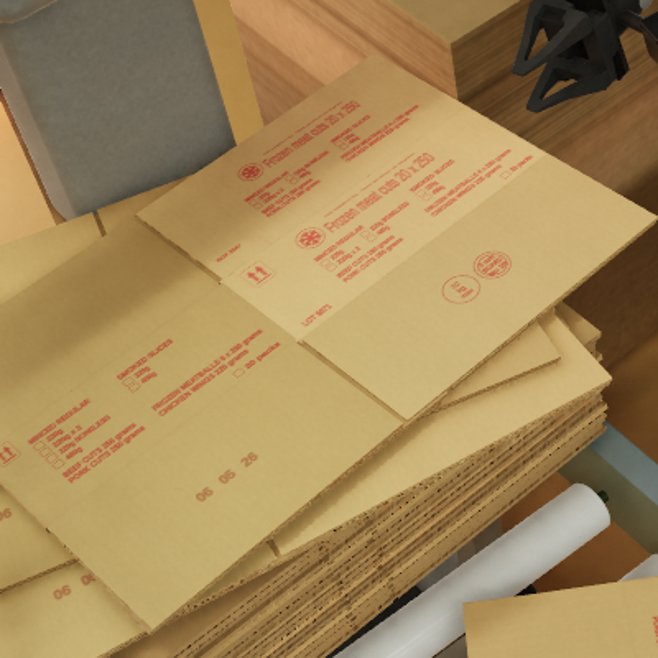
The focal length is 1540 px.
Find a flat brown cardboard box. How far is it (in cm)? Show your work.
Position in the image: (250, 389)
Edges: (26, 510), (501, 126)
Size in pixels = √((501 - 26)² + (510 - 126)²) = 611 px
Physical size ≈ 52.7 cm
Distance = focal length · physical size / size in pixels = 1540 · 52.7 / 611 = 132.8 cm
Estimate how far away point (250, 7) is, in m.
2.136
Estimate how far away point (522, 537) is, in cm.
133.9
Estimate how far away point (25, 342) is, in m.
1.270
